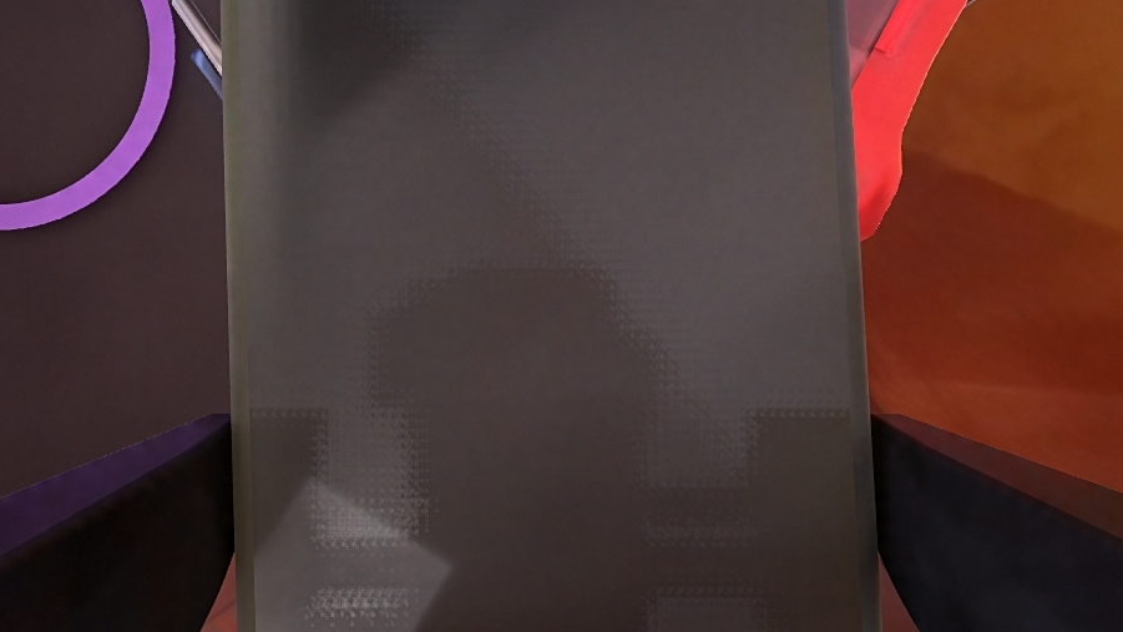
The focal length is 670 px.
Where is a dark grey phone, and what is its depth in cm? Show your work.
Location: (549, 349)
Edge pixels: (229, 357), (865, 338)
Size in the image = √((865 − 229)² + (357 − 338)²) = 636 px
True size ≈ 7.3 cm
Distance from the camera = focal length × true size / size in the image = 670 × 7.3 / 636 = 7.7 cm
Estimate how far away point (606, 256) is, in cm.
7.8
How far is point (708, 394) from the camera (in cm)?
7.7
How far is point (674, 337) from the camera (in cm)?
7.7
